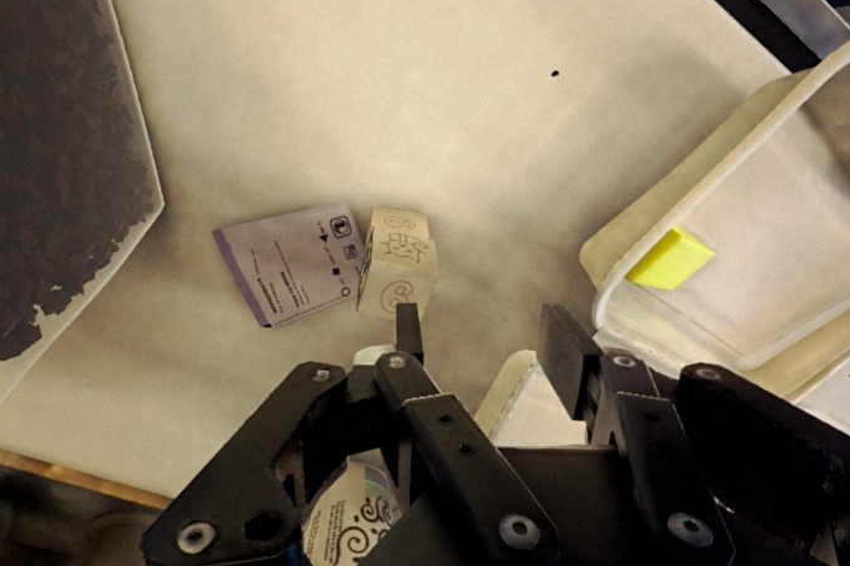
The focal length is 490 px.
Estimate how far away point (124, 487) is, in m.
0.390
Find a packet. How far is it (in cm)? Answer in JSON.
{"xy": [265, 252], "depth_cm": 26.6}
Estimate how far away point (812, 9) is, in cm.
25.5
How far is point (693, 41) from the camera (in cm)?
21.4
